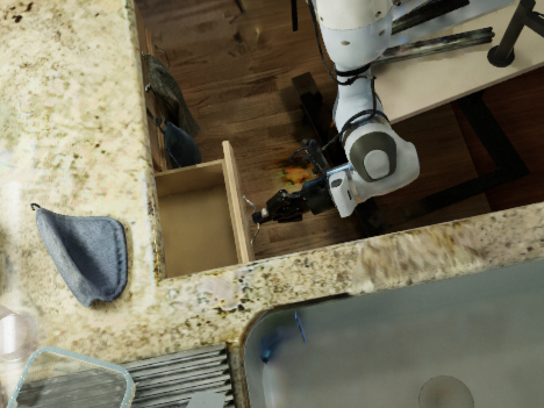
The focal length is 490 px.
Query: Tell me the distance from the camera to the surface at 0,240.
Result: 96.3cm.
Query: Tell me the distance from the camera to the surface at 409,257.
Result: 87.9cm.
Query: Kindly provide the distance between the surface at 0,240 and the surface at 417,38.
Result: 104.3cm.
